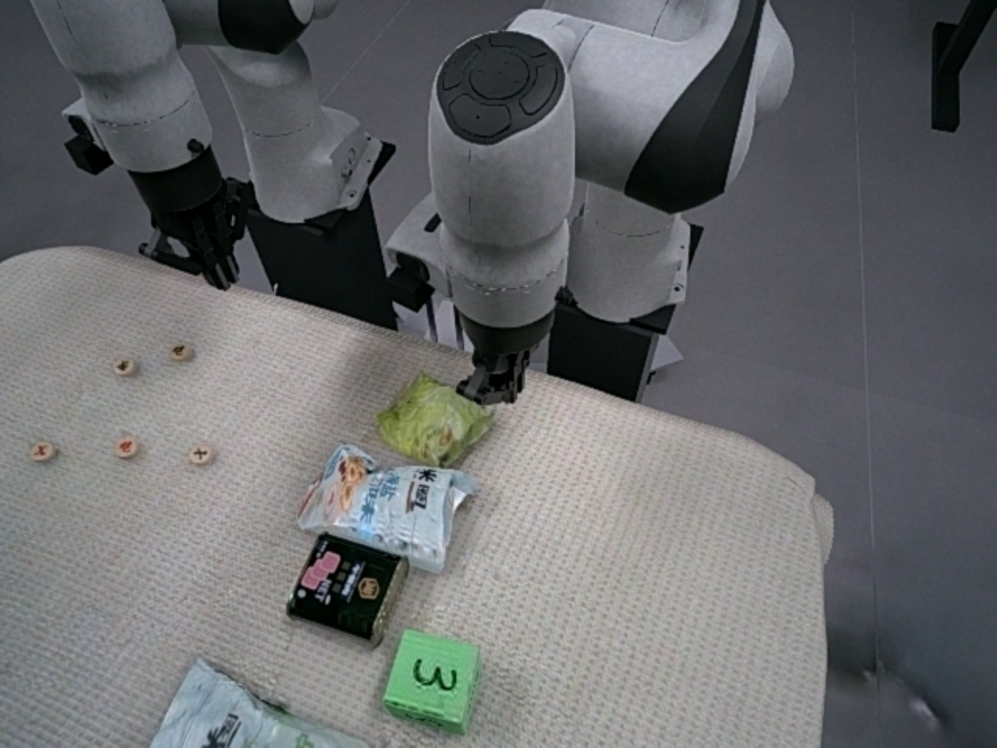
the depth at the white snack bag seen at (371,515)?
~76.0 centimetres
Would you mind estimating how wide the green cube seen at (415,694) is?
~7.7 centimetres
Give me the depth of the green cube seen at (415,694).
~63.2 centimetres
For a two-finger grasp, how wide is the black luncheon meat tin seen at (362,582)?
~10.4 centimetres
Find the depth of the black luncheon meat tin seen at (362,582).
~71.1 centimetres
